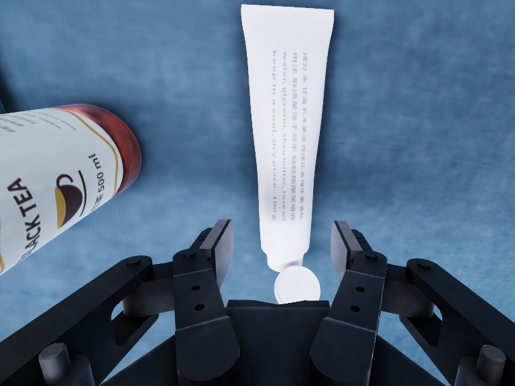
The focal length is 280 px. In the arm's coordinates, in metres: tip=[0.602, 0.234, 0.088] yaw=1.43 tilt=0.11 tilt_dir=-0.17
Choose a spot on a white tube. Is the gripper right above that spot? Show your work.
White tube: at (275, 49)
Where the gripper would land: (283, 211)
Error right in the picture ≈ -0.005 m
Error up in the picture ≈ 0.095 m
Picture right, in the arm's axes = (cos(yaw), sin(yaw)) = (cos(1.43), sin(1.43)) = (0.140, 0.990)
Picture up, in the arm's axes = (-sin(yaw), cos(yaw)) = (-0.990, 0.140)
Move = error right · picture right + error up · picture up = -0.005 · (0.140, 0.990) + 0.095 · (-0.990, 0.140) = (-0.095, 0.008) m
Target = tip + move = (0.602, 0.234) + (-0.095, 0.008) = (0.507, 0.242) m
Distance to move = √((-0.095)² + 0.008²) = 0.095 m
Lined up (within 0.02 m)? 0.095 ≥ 0.02, so no
